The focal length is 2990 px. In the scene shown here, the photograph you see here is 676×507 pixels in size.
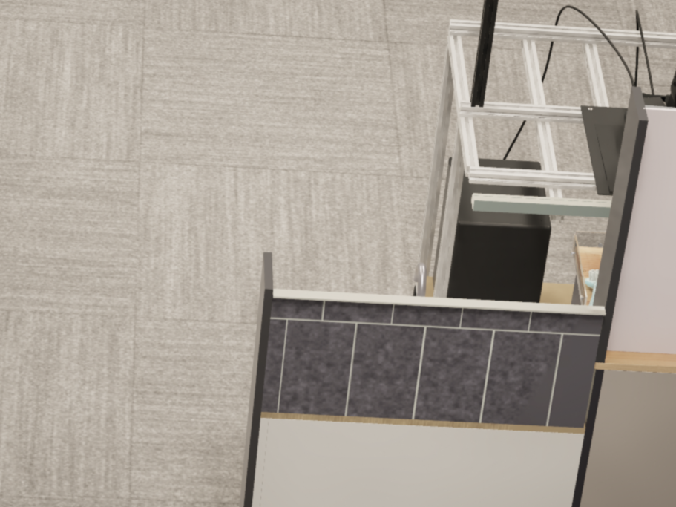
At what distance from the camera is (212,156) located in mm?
5719

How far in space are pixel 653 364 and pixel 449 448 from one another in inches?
12.72

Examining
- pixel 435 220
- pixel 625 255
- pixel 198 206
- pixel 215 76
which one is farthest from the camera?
pixel 215 76

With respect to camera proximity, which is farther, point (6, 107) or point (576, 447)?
point (6, 107)

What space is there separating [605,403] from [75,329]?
1.247m

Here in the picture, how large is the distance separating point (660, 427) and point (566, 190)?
56.87 inches

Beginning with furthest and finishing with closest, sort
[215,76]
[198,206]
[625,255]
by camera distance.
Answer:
1. [215,76]
2. [198,206]
3. [625,255]

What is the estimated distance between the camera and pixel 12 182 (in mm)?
5581

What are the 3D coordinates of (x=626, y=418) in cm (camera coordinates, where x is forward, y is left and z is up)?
(432.9, -41.8, -23.8)

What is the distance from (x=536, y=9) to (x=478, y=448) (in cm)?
211.7

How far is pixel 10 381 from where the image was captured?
508.7 cm

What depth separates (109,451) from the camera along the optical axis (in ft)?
16.258

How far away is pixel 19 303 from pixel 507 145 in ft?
3.619

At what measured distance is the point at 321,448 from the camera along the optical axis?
4339 millimetres

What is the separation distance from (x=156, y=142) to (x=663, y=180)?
180.2 cm

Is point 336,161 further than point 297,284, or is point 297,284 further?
point 336,161

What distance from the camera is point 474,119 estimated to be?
5.915m

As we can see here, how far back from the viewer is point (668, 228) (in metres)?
4.176

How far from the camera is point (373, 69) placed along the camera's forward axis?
6037 mm

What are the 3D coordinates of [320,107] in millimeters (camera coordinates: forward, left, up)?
(5900, 35, 288)

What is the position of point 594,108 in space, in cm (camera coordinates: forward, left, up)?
(482.7, -41.4, 23.4)

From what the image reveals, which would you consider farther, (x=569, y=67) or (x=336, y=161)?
(x=569, y=67)

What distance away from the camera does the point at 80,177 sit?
5.616 metres
